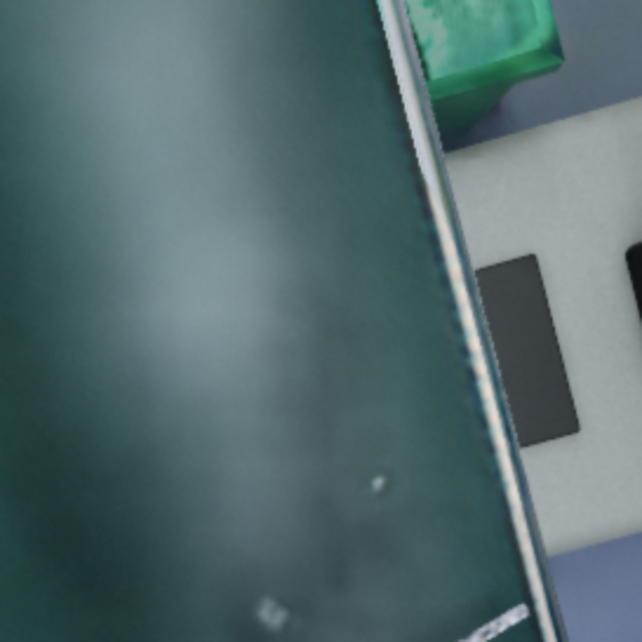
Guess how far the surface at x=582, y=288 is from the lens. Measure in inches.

28.1 inches.

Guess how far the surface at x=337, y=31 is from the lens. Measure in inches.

5.4 inches.

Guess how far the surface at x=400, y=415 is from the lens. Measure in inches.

5.1 inches.

